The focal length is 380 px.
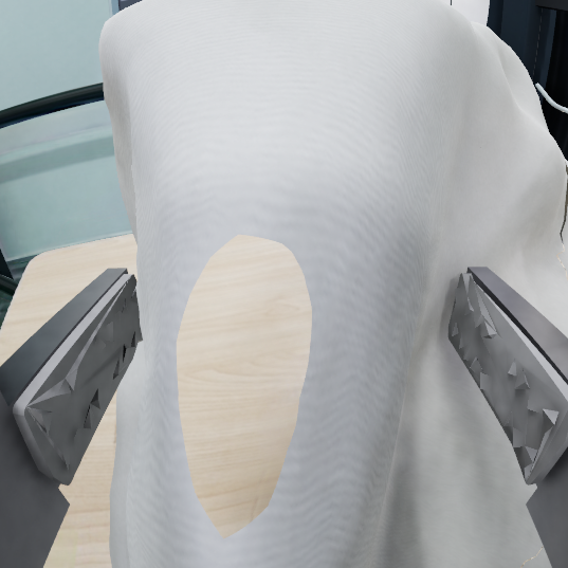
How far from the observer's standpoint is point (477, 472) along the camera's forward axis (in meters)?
0.074

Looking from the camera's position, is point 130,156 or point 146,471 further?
point 130,156

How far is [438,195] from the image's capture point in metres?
0.037

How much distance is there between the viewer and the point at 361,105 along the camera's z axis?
22mm

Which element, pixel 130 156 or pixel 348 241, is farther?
pixel 130 156

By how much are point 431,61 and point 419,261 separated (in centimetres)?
2.2

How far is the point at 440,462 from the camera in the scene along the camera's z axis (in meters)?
0.071

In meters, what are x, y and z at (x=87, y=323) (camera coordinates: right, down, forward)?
(-0.030, 0.006, 0.052)

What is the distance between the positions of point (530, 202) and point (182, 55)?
0.287 ft

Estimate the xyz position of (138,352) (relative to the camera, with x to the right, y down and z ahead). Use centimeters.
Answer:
(-4.6, 2.2, 11.2)

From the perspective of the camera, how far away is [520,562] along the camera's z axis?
6.8 cm

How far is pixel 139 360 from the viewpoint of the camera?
0.111 m

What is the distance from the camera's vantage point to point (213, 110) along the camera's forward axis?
22mm

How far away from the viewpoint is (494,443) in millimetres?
79

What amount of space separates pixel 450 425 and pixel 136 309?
0.073 m

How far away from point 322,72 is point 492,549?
100mm

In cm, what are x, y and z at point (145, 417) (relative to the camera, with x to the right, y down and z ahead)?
(-0.9, 0.8, 2.1)

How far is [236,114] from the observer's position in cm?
2.1

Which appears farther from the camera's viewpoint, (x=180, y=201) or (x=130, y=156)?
(x=130, y=156)
